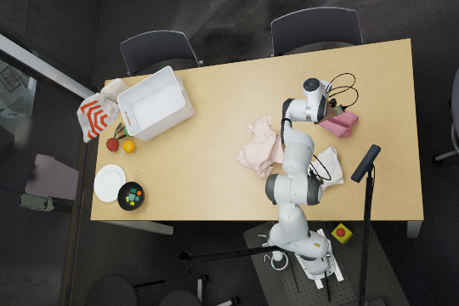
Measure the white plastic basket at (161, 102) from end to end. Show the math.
Real size ≈ 40.1 cm
Endpoints: (125, 121), (184, 88)
Size in pixels = √((184 − 125)² + (121 − 88)²) = 68 px
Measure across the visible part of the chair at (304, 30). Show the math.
Real size ≈ 45.8 cm
Endpoints: (272, 35), (359, 23)
Size in pixels = √((359 − 272)² + (35 − 23)²) = 88 px
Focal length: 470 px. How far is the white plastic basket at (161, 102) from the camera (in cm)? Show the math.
Depth = focal length × real size ÷ size in pixels = 470 × 40.1 ÷ 68 = 277.2 cm
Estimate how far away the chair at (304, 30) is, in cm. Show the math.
Depth = focal length × real size ÷ size in pixels = 470 × 45.8 ÷ 88 = 244.6 cm
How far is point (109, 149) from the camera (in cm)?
282.7
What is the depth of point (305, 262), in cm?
221.6
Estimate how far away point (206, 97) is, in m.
2.714
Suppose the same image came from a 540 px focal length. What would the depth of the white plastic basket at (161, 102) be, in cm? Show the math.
Depth = focal length × real size ÷ size in pixels = 540 × 40.1 ÷ 68 = 318.4 cm
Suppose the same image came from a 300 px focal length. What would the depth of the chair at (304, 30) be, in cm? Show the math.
Depth = focal length × real size ÷ size in pixels = 300 × 45.8 ÷ 88 = 156.1 cm
